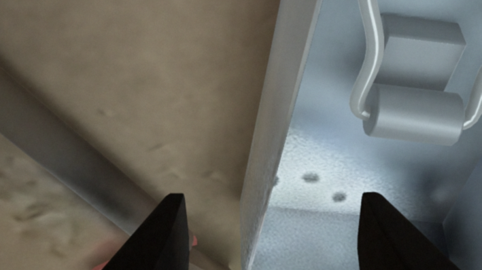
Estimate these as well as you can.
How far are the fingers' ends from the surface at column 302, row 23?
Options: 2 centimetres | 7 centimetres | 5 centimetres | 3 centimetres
7 centimetres
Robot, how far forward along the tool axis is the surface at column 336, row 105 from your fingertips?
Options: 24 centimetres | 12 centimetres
12 centimetres
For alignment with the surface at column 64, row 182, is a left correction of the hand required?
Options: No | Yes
Yes
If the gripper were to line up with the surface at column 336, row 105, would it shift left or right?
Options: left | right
right
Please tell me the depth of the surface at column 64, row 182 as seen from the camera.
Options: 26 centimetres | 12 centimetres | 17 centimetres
26 centimetres
